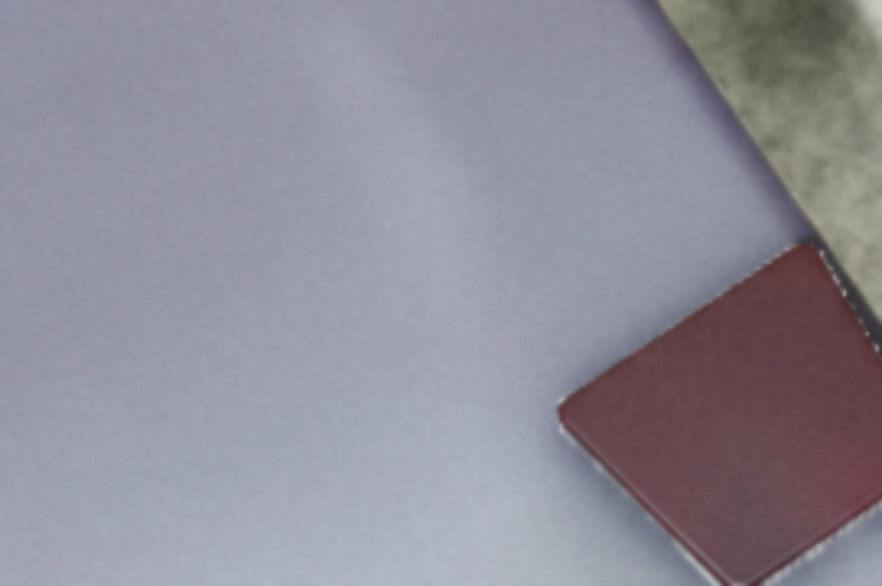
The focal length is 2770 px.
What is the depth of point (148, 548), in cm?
74.5
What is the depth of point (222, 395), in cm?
75.2
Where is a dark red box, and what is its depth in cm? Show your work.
Pixel: (733, 415)
Edge pixels: (639, 510), (878, 351)
Apparent span = √((878 - 639)² + (510 - 351)²) = 287 px
Real span ≈ 7.3 cm
Depth = focal length · real span / apparent span = 2770 · 7.3 / 287 = 70.5 cm
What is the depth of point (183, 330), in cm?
75.8
